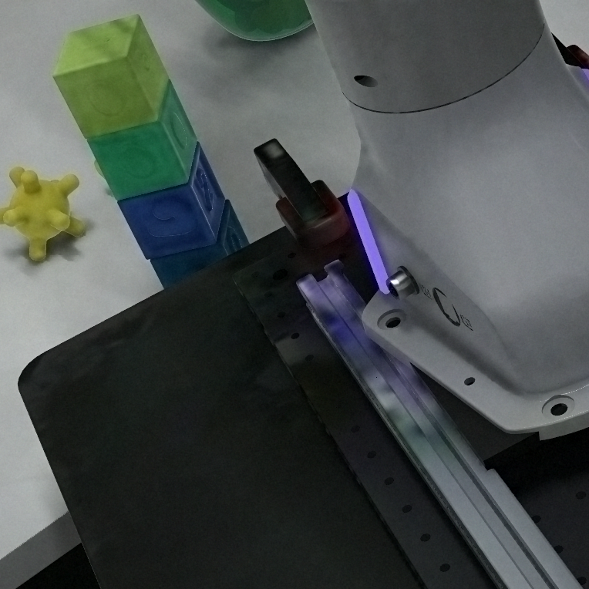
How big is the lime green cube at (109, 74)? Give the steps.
Real size ≈ 7.5 cm
Opposite edges: (96, 24), (124, 128)
Apparent size = √((124 − 96)² + (128 − 24)²) = 108 px
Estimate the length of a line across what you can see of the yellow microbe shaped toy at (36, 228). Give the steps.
Real size ≈ 6.3 cm
Opposite edges: (32, 259), (43, 179)
Apparent size = √((43 − 32)² + (259 − 179)²) = 81 px
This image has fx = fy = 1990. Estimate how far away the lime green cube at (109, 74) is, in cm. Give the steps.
Depth = focal length × real size ÷ apparent size = 1990 × 7.5 ÷ 108 = 138.2 cm
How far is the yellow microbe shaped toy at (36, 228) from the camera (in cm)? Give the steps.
Depth = focal length × real size ÷ apparent size = 1990 × 6.3 ÷ 81 = 154.8 cm
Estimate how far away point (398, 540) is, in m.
1.004
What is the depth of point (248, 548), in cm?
105.9
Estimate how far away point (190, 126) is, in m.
1.390
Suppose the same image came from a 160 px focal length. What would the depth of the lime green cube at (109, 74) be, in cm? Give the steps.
Depth = focal length × real size ÷ apparent size = 160 × 7.5 ÷ 108 = 11.1 cm
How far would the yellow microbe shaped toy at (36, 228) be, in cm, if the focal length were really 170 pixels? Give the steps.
Depth = focal length × real size ÷ apparent size = 170 × 6.3 ÷ 81 = 13.2 cm
